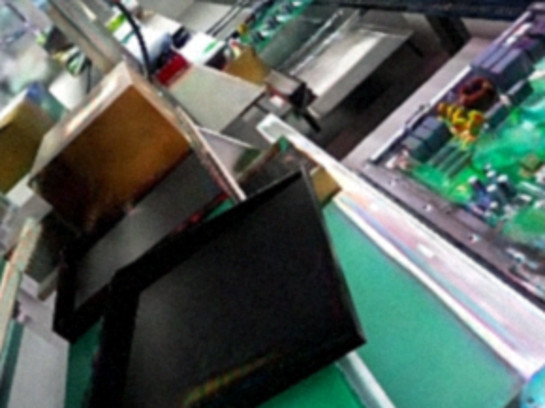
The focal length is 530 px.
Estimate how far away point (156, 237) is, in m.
0.516
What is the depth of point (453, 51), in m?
1.055
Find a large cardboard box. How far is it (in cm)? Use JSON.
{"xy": [83, 145], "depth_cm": 59.5}
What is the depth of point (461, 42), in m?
1.034
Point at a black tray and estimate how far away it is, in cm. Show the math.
Location: (273, 294)
Edges: (82, 400), (336, 251)
Apparent span = sqrt((336 - 82)**2 + (400 - 251)**2) = 294 px
Real span ~ 19.2 cm
Depth = focal length * real span / apparent span = 530 * 19.2 / 294 = 34.6 cm
